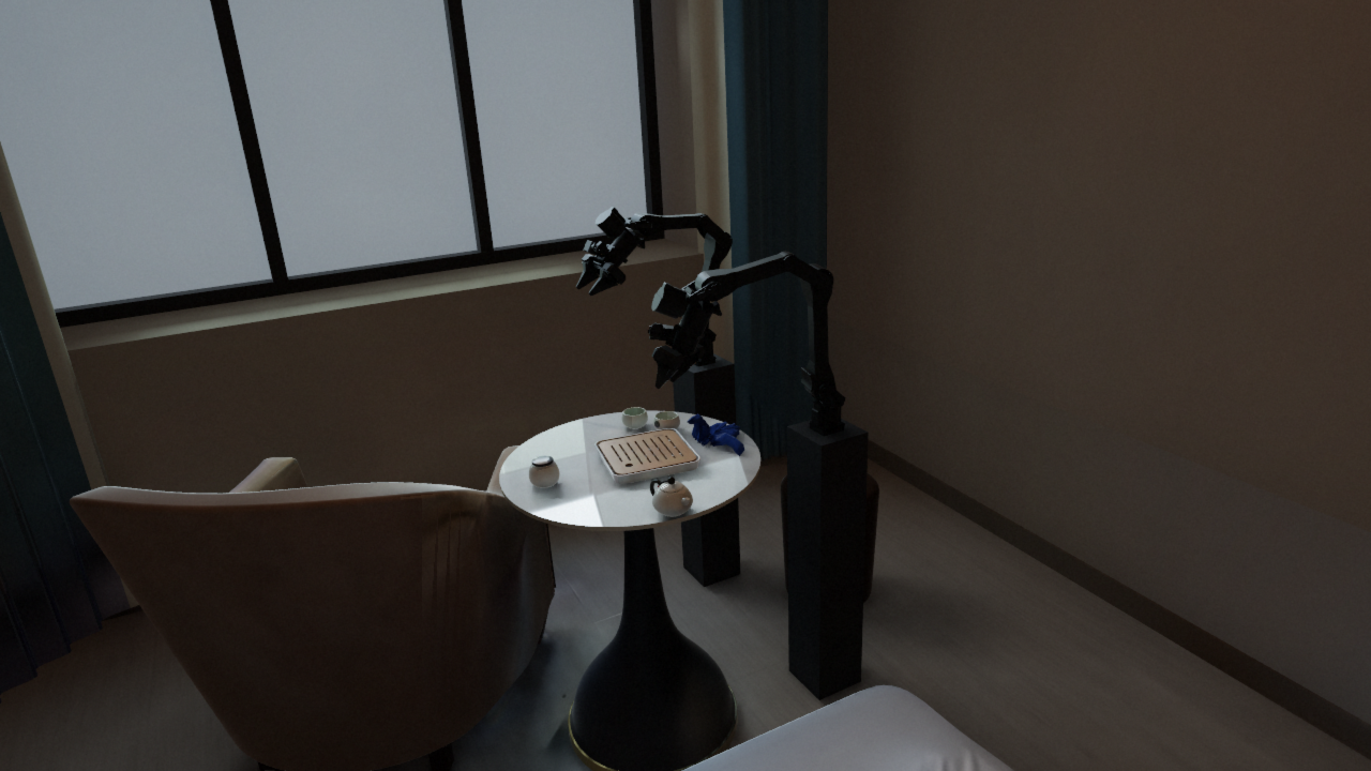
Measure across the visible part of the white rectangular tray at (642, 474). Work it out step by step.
True span ≈ 20.9 cm
Edges: (604, 463), (691, 446)
Span in the image = sqrt((691 - 604)^2 + (463 - 446)^2) = 89 px
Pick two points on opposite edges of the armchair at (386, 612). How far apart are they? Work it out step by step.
True span ≈ 96.8 cm
Edges: (152, 624), (550, 604)
Span in the image = sqrt((550 - 152)^2 + (624 - 604)^2) = 399 px
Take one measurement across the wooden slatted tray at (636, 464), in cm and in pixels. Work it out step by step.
True span ≈ 18.9 cm
Edges: (607, 459), (686, 444)
Span in the image = sqrt((686 - 607)^2 + (459 - 444)^2) = 80 px
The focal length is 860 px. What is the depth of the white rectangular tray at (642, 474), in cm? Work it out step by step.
Distance from the camera = focal length * true span / span in the image = 860 * 20.9 / 89 = 202.0 cm
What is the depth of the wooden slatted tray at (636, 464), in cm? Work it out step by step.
Distance from the camera = focal length * true span / span in the image = 860 * 18.9 / 80 = 203.2 cm
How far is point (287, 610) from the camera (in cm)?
169.1
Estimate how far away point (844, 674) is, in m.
2.29
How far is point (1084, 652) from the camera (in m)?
2.40
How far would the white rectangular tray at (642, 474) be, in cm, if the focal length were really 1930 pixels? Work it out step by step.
Distance from the camera = focal length * true span / span in the image = 1930 * 20.9 / 89 = 453.2 cm
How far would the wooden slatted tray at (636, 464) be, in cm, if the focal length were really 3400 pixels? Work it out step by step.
Distance from the camera = focal length * true span / span in the image = 3400 * 18.9 / 80 = 803.2 cm
